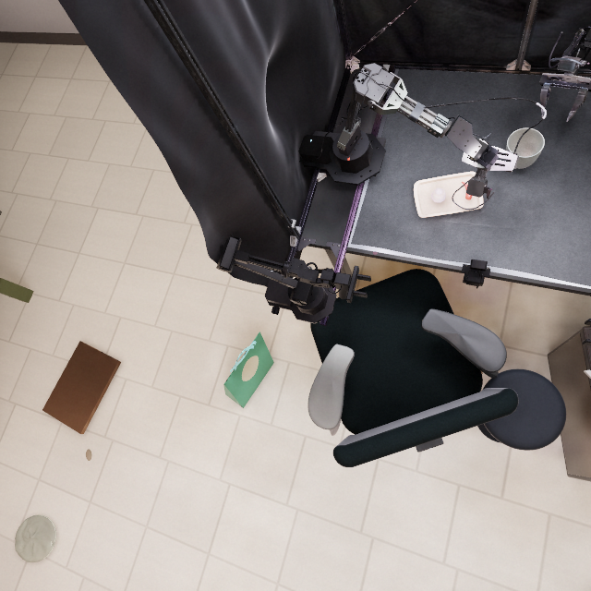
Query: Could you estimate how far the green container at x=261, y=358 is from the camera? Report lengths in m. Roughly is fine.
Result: 2.2
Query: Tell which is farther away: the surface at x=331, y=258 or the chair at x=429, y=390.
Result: surface at x=331, y=258
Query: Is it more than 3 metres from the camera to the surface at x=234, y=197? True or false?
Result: false
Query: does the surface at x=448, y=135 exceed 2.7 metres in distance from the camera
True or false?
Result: false
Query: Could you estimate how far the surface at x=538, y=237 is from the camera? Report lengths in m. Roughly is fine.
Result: 1.4
